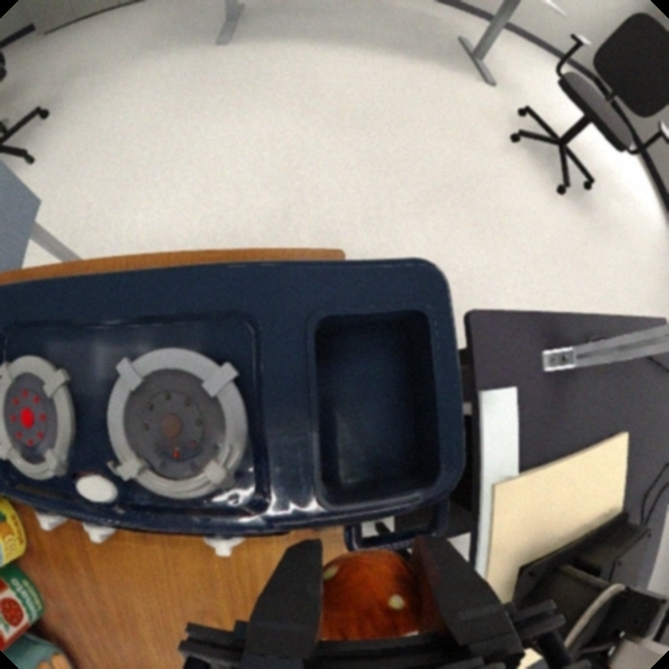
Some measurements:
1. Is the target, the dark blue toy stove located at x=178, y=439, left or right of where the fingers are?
left
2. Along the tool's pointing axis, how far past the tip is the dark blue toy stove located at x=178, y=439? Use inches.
2.4
